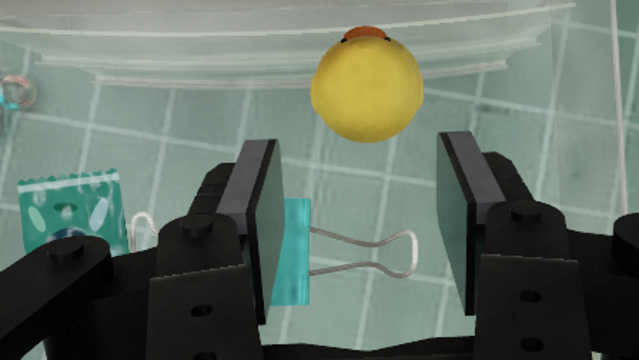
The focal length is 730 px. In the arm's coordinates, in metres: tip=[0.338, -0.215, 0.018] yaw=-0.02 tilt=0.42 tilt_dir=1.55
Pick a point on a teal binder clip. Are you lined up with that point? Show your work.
Teal binder clip: at (295, 207)
Spot straight below the gripper: (358, 182)
Gap right in the picture ~ -0.021 m
Gap up in the picture ~ -0.007 m
Picture right, in the arm's axes = (cos(yaw), sin(yaw)) = (cos(-0.02), sin(-0.02)) = (1.000, -0.020)
Picture up, in the arm's axes = (-sin(yaw), cos(yaw)) = (0.020, 1.000)
Move = gap right * picture right + gap up * picture up = -0.021 * (1.000, -0.020) + (-0.007) * (0.020, 1.000) = (-0.021, -0.007) m
New position = tip + move = (0.338, -0.215) + (-0.021, -0.007) = (0.317, -0.222) m
Length of the move = sqrt((-0.021)**2 + (-0.007)**2) = 0.022 m
Lined up (within 0.02 m)? 0.022 >= 0.02, so no
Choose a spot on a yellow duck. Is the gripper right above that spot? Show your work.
Yellow duck: at (368, 103)
Spot straight below the gripper: (358, 182)
Gap right in the picture ~ 0.004 m
Gap up in the picture ~ 0.023 m
Picture right, in the arm's axes = (cos(yaw), sin(yaw)) = (cos(-0.02), sin(-0.02)) = (1.000, -0.020)
Picture up, in the arm's axes = (-sin(yaw), cos(yaw)) = (0.020, 1.000)
Move = gap right * picture right + gap up * picture up = 0.004 * (1.000, -0.020) + 0.023 * (0.020, 1.000) = (0.004, 0.023) m
New position = tip + move = (0.338, -0.215) + (0.004, 0.023) = (0.342, -0.192) m
Length of the move = sqrt(0.004**2 + 0.023**2) = 0.023 m
Lined up (within 0.02 m)? 0.023 >= 0.02, so no
